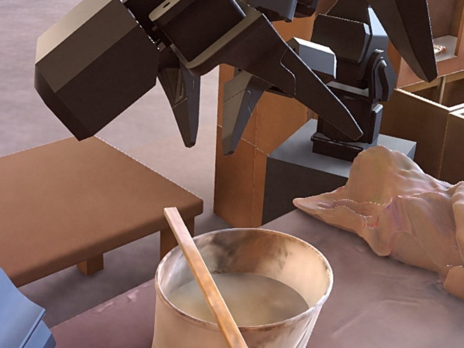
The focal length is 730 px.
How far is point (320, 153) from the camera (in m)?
0.876
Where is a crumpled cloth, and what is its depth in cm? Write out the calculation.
Location: (429, 220)
Edge pixels: (403, 262), (446, 182)
Apparent span = √((446 − 403)² + (262 − 182)²) = 91 px
True span ≈ 8.3 cm
Depth = focal length × true span / apparent span = 730 × 8.3 / 91 = 66.6 cm
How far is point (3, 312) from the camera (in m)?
0.351
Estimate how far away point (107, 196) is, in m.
1.030
